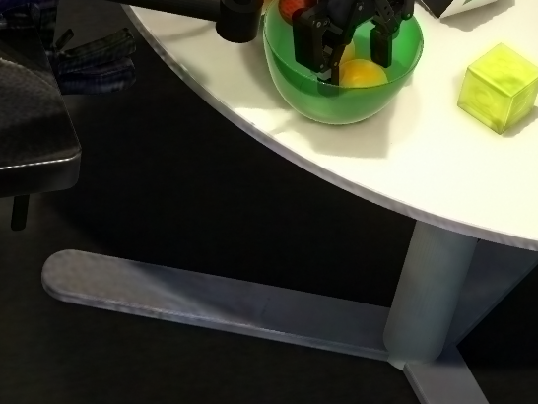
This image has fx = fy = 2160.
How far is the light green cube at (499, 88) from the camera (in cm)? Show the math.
Actual size ≈ 7.4 cm
Edge pixels: (478, 120), (522, 56)
Apparent size = sqrt((522 - 478)^2 + (120 - 56)^2) = 78 px
Distance from the camera = focal length * actual size / apparent size = 2160 * 7.4 / 78 = 204.9 cm
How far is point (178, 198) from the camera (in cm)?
296.9
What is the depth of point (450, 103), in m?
2.084
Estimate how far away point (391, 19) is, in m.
2.010
